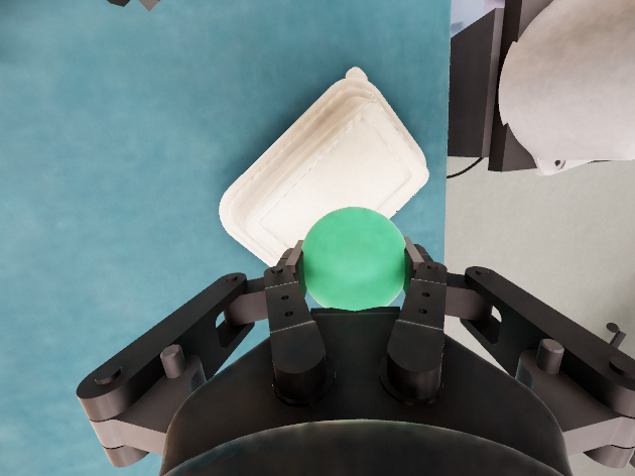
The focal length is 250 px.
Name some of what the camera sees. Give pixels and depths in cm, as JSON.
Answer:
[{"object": "green ball", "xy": [357, 241], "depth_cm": 11.7}]

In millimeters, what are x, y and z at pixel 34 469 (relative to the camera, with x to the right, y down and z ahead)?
(-296, 244, 322)

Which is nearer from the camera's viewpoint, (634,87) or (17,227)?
(634,87)

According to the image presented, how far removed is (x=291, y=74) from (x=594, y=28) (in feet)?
0.761

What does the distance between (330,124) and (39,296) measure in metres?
0.298

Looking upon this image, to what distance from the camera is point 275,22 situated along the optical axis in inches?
8.02

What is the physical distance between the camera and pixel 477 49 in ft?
0.798

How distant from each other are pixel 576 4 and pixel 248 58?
27.3cm

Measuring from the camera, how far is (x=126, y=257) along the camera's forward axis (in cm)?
25.6

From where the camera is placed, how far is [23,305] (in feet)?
0.855

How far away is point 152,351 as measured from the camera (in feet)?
0.256

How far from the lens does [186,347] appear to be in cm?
8.6

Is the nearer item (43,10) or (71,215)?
(43,10)

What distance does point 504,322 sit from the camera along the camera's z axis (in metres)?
0.080

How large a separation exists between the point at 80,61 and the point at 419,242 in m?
0.337

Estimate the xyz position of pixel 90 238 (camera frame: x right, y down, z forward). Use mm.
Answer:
(-194, -2, 247)

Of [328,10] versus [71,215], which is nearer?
[328,10]

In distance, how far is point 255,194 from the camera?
21.0 cm
